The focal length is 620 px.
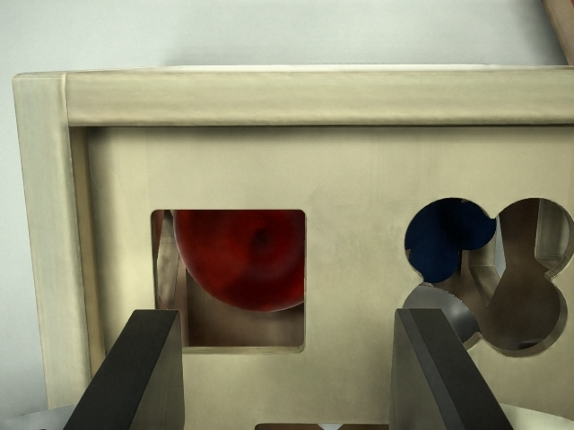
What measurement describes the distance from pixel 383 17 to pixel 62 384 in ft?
0.619

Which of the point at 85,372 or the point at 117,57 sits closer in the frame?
the point at 85,372

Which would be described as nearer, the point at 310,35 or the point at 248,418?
the point at 248,418

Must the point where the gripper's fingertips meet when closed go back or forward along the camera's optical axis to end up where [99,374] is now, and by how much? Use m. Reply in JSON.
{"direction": "back", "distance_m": 0.026}

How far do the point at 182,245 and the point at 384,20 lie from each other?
0.127 m

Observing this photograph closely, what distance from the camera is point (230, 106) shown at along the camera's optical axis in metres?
0.121

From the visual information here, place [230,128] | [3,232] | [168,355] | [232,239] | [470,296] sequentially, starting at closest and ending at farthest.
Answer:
[168,355] → [230,128] → [232,239] → [470,296] → [3,232]

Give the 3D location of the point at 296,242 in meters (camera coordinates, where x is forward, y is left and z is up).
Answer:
(0.196, -0.003, -0.009)

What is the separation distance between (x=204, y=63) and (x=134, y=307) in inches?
5.59

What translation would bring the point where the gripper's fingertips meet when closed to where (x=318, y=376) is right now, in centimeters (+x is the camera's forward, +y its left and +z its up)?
(4.6, -0.8, -1.4)

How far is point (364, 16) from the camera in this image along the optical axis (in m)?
0.253

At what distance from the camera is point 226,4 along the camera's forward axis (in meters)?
0.252

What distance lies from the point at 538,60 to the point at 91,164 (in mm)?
199

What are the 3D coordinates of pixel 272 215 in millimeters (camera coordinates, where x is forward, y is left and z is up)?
(195, 5, 0)

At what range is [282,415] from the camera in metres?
0.151

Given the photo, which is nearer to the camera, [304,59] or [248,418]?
[248,418]

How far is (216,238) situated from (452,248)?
0.279 feet

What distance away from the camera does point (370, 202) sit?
0.138 metres

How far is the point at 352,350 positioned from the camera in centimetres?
14.7

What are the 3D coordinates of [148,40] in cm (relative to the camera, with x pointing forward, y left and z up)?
(25.5, 5.7, 7.2)

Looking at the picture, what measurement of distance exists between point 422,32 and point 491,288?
10.7 centimetres

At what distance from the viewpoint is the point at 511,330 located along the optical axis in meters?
0.206

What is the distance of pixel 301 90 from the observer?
0.121m

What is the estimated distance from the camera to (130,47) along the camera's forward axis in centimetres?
25.6

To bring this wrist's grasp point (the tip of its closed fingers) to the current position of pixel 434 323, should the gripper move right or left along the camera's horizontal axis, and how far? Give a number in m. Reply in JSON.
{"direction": "right", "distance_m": 0.022}

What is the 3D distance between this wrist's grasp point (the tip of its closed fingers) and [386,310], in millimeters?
48

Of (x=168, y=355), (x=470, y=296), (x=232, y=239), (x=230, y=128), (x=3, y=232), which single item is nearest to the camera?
(x=168, y=355)
